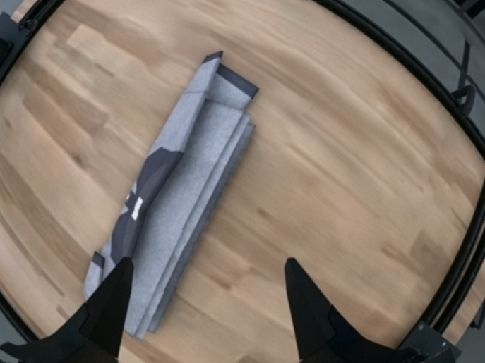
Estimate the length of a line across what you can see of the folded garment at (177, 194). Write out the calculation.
True size ≈ 9.8 cm
Edge pixels: (138, 175), (213, 211)
Size in pixels = √((213 − 138)² + (211 − 175)²) = 83 px
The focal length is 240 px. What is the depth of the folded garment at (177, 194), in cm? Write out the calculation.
Distance from the camera = focal length × true size ÷ size in pixels = 240 × 9.8 ÷ 83 = 28.3 cm
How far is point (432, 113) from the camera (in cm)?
26.6
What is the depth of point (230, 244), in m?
0.28
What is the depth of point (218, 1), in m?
0.31
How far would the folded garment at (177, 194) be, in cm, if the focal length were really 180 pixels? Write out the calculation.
Distance from the camera = focal length × true size ÷ size in pixels = 180 × 9.8 ÷ 83 = 21.3 cm
